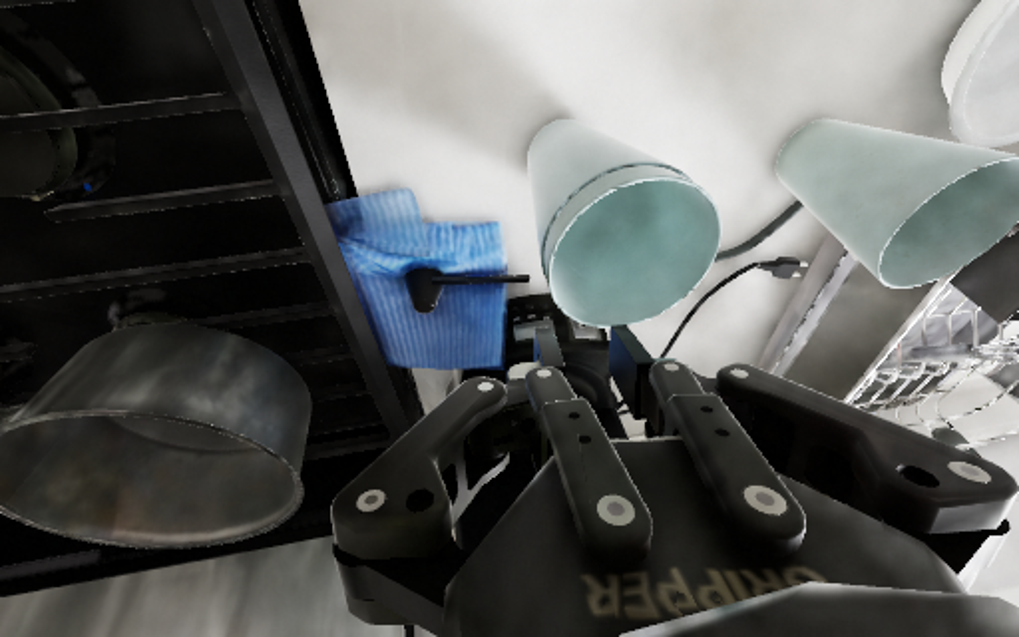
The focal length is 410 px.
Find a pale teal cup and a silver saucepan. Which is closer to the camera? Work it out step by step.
Pale teal cup: pixel (651, 215), depth ≈ 25.0 cm
Silver saucepan: pixel (132, 468), depth ≈ 36.0 cm
Comparison: 25.0 < 36.0
Closer to the camera: pale teal cup
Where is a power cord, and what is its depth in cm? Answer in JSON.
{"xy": [789, 269], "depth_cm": 41.0}
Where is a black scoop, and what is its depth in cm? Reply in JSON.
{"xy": [418, 279], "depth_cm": 33.9}
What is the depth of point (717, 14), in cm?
26.4
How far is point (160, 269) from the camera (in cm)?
28.1
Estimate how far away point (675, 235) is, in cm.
23.2
